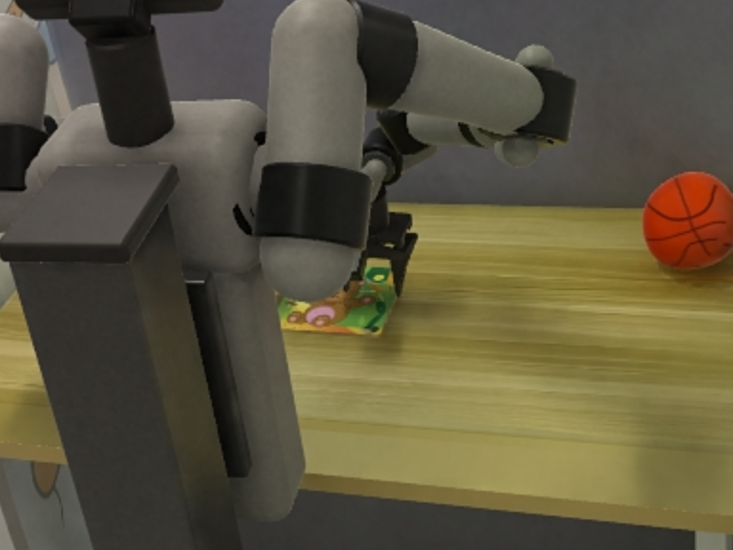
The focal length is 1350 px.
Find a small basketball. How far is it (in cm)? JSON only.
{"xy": [672, 235], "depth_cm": 161.5}
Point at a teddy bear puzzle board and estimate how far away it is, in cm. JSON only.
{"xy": [312, 327], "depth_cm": 169.3}
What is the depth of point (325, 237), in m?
1.086
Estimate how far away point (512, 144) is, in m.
1.285
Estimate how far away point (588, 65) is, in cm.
173.5
